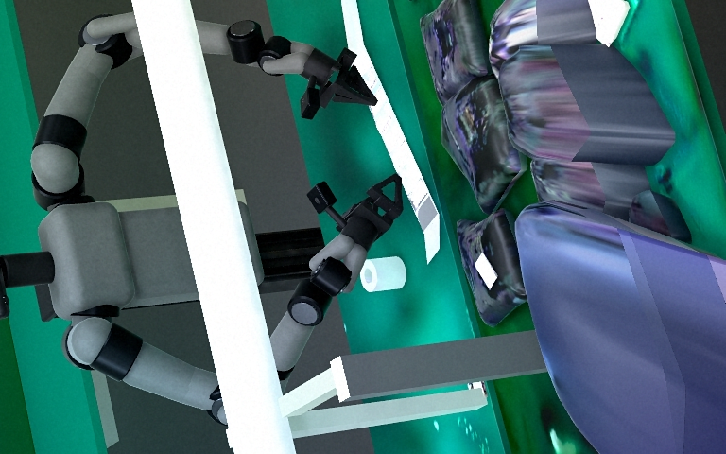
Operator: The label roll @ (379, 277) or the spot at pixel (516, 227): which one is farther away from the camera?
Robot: label roll @ (379, 277)
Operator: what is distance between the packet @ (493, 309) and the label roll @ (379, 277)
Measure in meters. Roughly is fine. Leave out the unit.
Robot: 0.3
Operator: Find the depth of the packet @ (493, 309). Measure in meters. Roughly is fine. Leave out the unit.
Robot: 3.4
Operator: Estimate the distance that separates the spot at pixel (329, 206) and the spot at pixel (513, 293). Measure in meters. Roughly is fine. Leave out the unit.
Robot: 0.4
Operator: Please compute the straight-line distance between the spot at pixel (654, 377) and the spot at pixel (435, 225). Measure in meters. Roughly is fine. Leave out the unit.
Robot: 0.8
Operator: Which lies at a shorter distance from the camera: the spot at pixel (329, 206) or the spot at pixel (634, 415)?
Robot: spot at pixel (634, 415)
